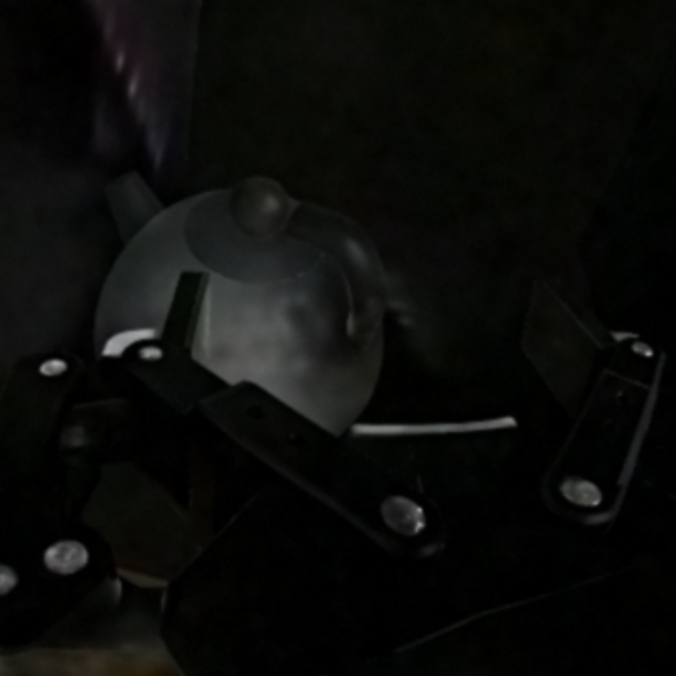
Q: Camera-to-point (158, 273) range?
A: Roughly 217 millimetres.
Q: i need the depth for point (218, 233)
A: Roughly 222 millimetres.
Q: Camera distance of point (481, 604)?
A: Roughly 71 millimetres.
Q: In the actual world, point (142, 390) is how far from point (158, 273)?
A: Roughly 122 millimetres.
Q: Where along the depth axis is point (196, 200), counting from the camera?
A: Roughly 241 millimetres.
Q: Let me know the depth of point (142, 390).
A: Roughly 104 millimetres.
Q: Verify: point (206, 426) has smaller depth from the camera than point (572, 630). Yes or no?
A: No.
